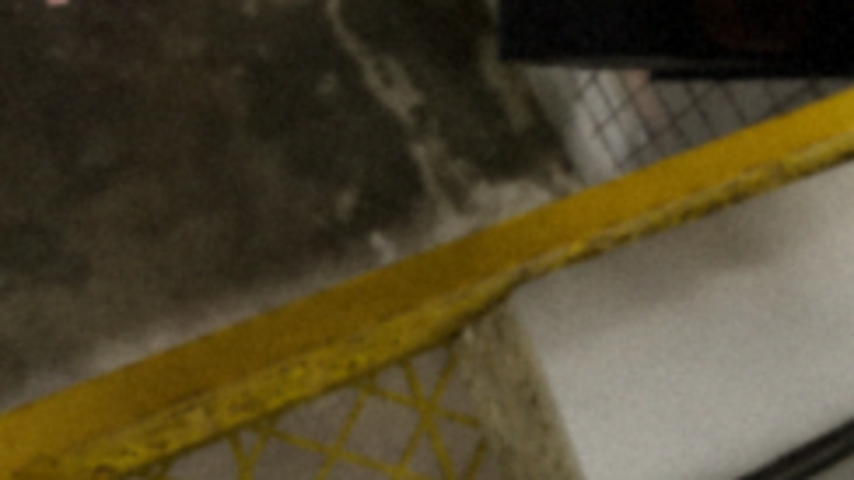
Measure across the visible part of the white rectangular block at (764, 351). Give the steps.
Physical size ≈ 7.4 cm
Endpoints: (696, 220), (811, 440)
Apparent size = √((811 - 696)² + (440 - 220)²) = 248 px
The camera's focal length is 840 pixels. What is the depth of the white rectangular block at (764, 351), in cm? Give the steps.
Depth = focal length · physical size / apparent size = 840 · 7.4 / 248 = 25.1 cm
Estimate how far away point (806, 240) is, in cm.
27.9
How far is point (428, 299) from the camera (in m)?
0.21
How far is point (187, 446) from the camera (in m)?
0.28
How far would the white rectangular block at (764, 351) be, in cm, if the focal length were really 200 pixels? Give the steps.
Depth = focal length · physical size / apparent size = 200 · 7.4 / 248 = 6.0 cm
